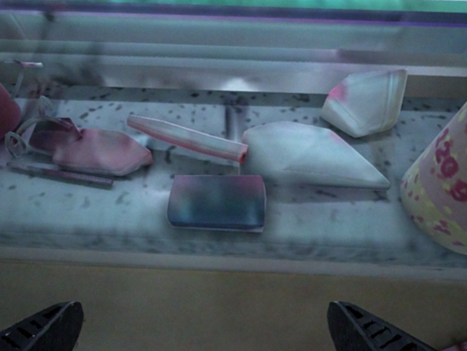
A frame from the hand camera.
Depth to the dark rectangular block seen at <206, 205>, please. The z-distance from the camera to the dark rectangular block seen at <206, 205> is 151 mm.
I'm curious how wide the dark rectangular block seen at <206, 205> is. The estimated width of the dark rectangular block seen at <206, 205> is 33 mm.
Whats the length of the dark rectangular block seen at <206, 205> From one end to the other, the dark rectangular block seen at <206, 205> is roughly 57 mm.
